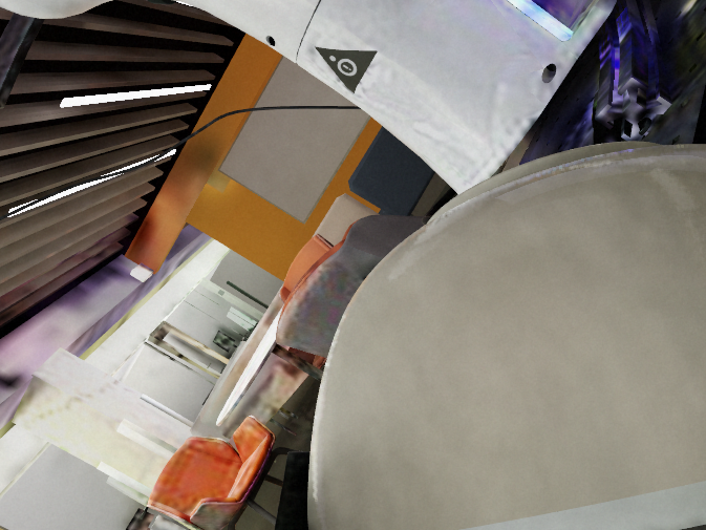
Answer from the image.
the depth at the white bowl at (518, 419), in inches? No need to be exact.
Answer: 4 inches
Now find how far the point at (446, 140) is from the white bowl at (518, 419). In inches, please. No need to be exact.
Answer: 14 inches
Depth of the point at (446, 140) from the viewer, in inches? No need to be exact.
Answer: 17 inches
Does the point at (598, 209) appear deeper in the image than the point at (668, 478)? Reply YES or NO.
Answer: YES
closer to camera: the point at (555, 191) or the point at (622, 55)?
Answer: the point at (555, 191)
